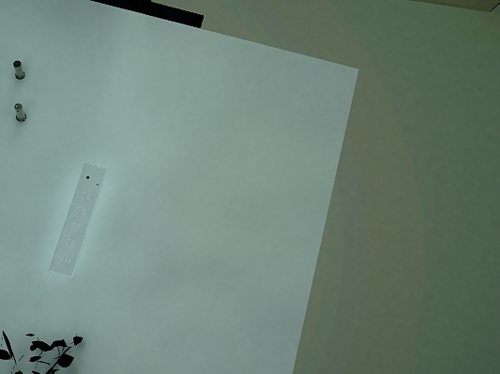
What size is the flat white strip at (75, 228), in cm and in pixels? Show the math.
Real size ≈ 29.2 cm
Edge pixels: (60, 275), (96, 165)
Size in pixels = √((96 - 60)² + (275 - 165)²) = 116 px
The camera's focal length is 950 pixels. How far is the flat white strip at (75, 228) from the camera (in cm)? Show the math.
Depth = focal length × real size / size in pixels = 950 × 29.2 / 116 = 239.1 cm
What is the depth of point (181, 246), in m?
2.33
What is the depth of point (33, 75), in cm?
246.4
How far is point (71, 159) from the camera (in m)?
2.39
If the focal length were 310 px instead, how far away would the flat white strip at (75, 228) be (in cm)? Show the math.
Depth = focal length × real size / size in pixels = 310 × 29.2 / 116 = 78.0 cm
